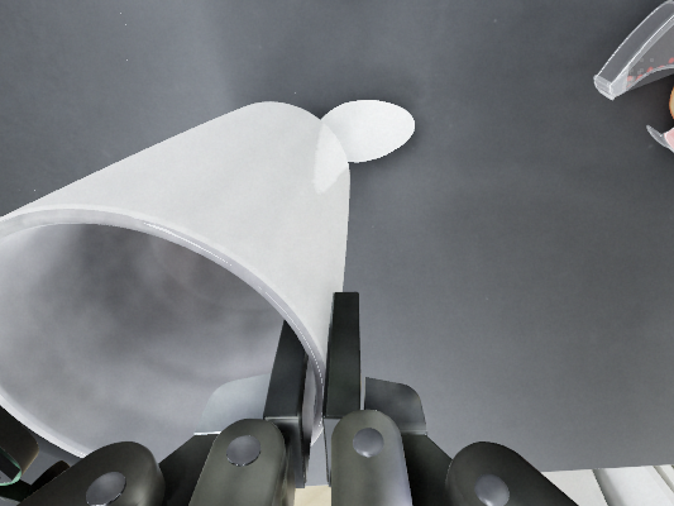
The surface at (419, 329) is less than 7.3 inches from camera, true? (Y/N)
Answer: N
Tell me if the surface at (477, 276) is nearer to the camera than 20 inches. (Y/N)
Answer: Y
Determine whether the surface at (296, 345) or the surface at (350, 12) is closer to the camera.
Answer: the surface at (296, 345)
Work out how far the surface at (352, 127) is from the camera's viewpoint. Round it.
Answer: 9 inches
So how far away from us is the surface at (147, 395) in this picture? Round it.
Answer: 5 inches
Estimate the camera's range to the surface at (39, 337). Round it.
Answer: 4 inches
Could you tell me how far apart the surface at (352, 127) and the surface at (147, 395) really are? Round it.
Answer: 6 inches
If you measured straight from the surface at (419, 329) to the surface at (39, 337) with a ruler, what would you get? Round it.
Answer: 9 inches
